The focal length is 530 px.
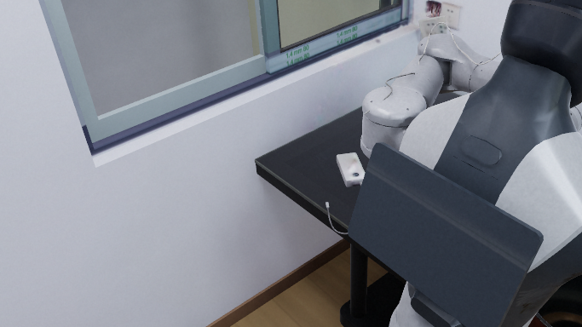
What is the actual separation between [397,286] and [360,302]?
0.250 metres

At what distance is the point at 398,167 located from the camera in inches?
30.88

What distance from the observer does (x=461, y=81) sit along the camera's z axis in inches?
44.36

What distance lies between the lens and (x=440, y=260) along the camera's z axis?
749 mm

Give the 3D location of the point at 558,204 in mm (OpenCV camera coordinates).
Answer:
(346, 53, 694)

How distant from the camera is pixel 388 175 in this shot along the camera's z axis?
0.799 meters

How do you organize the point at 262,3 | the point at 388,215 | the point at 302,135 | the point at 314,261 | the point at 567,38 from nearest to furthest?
the point at 567,38
the point at 388,215
the point at 262,3
the point at 302,135
the point at 314,261

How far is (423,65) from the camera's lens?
110.8cm

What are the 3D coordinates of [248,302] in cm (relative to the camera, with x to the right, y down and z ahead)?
(-17.6, 57.6, 219.1)

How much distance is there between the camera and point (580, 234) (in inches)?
27.36

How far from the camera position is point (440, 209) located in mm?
739

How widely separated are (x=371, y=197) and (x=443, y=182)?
0.432ft

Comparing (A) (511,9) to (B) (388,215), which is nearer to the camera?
(A) (511,9)

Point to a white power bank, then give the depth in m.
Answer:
[349, 164], 1.751 m

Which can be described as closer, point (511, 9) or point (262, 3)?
point (511, 9)

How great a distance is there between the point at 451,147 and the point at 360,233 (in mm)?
200

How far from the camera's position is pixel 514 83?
0.725m

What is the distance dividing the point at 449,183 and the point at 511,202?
8.4cm
